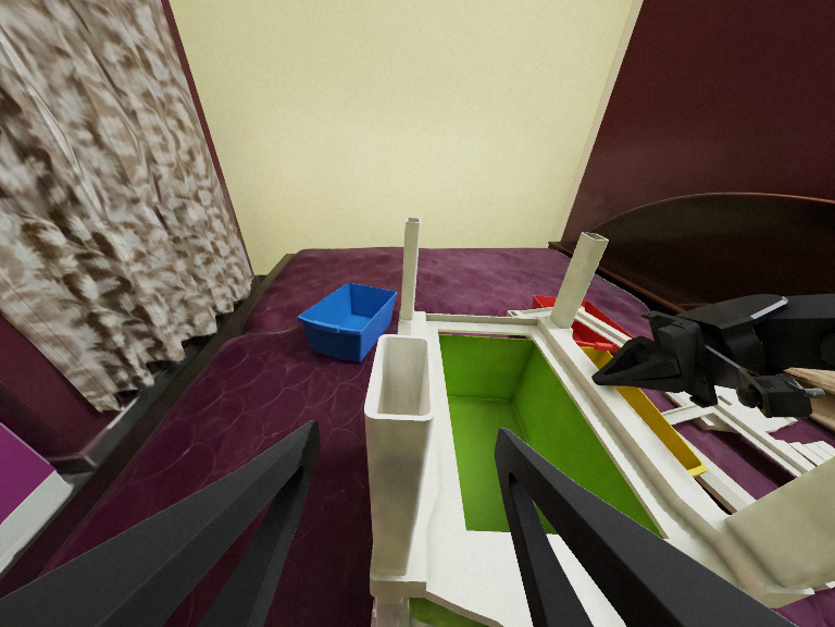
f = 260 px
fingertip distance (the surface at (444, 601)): 5.5 in.
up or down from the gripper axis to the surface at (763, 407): Down.
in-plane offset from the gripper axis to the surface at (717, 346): 12.8 in to the right; 1.8 in down.
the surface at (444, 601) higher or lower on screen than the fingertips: Lower.
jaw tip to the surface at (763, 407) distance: 12.4 in.
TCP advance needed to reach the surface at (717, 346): 6.6 in.
